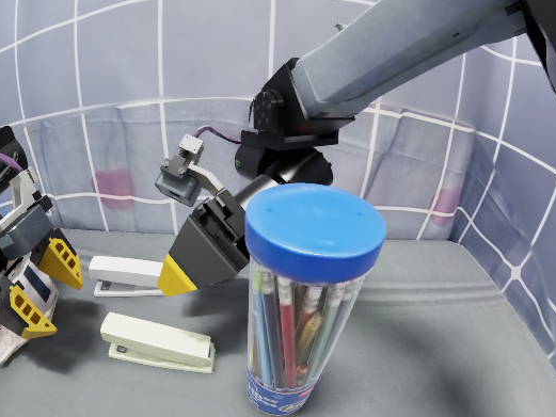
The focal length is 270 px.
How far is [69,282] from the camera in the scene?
0.743ft

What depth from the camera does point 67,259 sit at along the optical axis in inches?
8.68

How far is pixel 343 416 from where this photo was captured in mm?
199

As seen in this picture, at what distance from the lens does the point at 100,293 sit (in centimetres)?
29.4

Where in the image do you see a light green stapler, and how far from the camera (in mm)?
(143, 349), 213 mm

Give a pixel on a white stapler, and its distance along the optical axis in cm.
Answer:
(112, 272), 28.4 cm

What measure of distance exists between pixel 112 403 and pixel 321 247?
26.0 centimetres

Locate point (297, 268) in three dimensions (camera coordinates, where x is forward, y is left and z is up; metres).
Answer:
(0.101, -0.007, -0.023)

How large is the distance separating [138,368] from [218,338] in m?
0.098

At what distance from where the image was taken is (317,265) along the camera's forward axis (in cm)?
9.8

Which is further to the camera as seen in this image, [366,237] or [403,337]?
[403,337]

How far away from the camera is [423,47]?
0.412ft

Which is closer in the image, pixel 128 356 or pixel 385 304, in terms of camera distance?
pixel 128 356

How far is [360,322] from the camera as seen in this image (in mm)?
308

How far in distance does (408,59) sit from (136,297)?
1.260 ft

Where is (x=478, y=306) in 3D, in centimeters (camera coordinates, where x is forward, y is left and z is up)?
(32.7, -32.6, -15.0)

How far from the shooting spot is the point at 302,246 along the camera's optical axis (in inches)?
3.97

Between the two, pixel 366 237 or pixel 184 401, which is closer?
pixel 366 237

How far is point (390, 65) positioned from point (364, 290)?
0.301 meters
